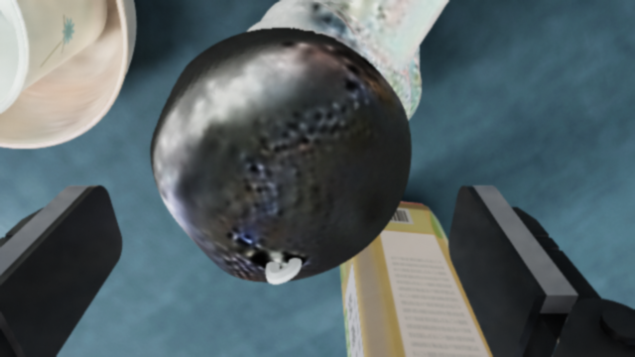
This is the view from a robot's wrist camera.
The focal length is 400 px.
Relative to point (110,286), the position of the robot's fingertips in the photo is higher.
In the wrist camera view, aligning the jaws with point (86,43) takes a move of 0.105 m left and 0.020 m up.
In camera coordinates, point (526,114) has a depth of 0.237 m.
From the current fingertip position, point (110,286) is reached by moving 0.150 m left, 0.163 m down and 0.134 m forward.
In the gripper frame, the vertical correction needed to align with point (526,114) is 0.026 m down.
